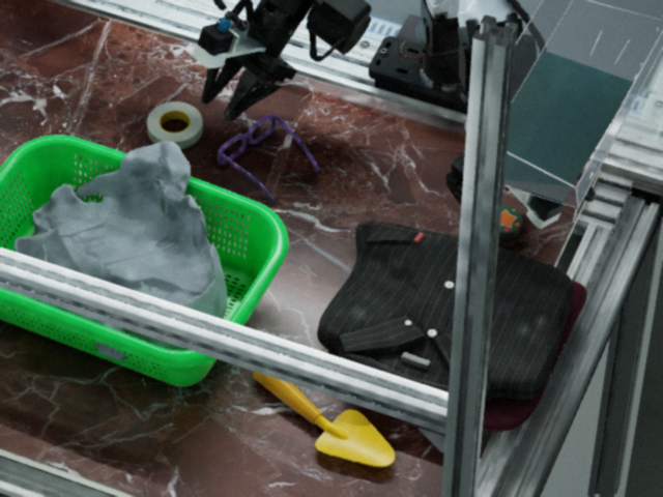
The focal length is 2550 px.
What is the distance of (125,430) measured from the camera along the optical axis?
9.839ft

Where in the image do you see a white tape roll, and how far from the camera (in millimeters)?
(164, 109), 3318 millimeters

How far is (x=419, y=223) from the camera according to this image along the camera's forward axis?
3.21 meters

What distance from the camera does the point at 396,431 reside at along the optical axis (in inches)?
118.19

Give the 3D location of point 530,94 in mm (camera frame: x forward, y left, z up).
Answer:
(2873, -225, 173)

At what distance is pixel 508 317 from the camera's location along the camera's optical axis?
9.991 feet

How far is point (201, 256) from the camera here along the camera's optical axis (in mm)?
3096

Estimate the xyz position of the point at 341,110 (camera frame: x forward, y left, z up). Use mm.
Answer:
(3339, -13, 181)

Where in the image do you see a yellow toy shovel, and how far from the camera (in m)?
[348, 428], 2.993 m

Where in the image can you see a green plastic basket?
(274, 242)

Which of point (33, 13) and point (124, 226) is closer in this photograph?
point (124, 226)

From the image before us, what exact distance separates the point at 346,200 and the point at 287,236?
18.8cm

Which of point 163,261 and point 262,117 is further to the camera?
point 262,117

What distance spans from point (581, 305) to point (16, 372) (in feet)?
2.26

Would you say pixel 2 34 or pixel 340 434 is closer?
pixel 340 434

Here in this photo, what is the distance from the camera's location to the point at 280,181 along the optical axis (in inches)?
128.24

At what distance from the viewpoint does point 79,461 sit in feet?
9.74

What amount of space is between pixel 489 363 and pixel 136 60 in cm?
70.9

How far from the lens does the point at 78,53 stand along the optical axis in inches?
134.05

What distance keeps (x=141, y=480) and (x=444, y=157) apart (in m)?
0.63
